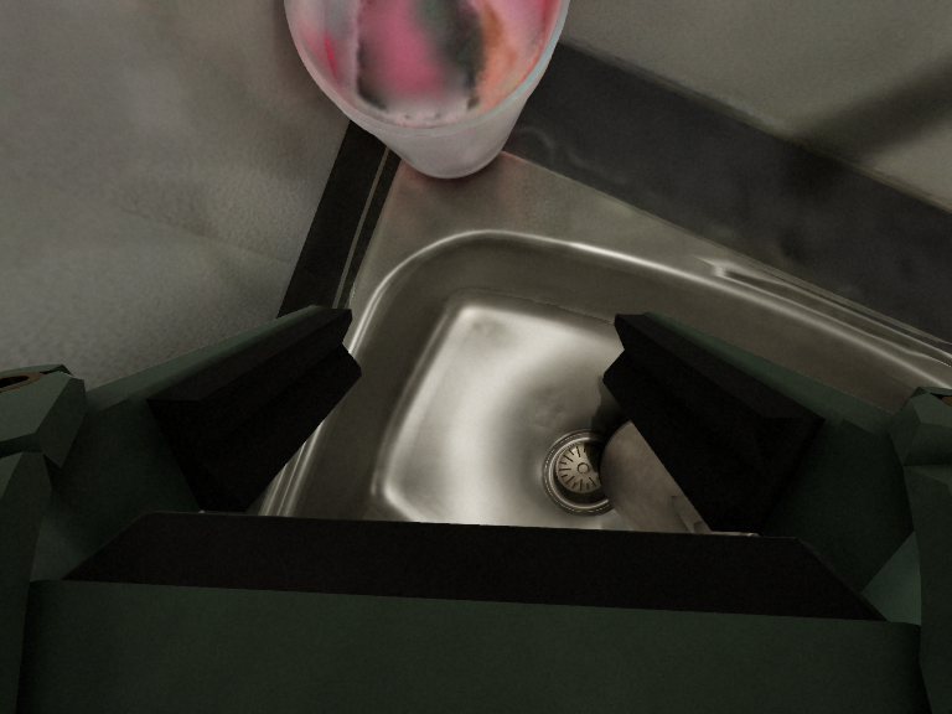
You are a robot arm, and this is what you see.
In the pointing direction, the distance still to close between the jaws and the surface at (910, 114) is 96 millimetres.
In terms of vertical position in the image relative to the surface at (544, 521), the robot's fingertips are further up.
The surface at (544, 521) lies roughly 408 millimetres from the fingertips.
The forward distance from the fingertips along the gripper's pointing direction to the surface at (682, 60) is 128 millimetres.
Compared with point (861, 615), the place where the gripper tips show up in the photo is higher.
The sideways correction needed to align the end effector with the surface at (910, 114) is 208 millimetres right.
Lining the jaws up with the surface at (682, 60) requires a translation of 108 millimetres right and 117 millimetres up.
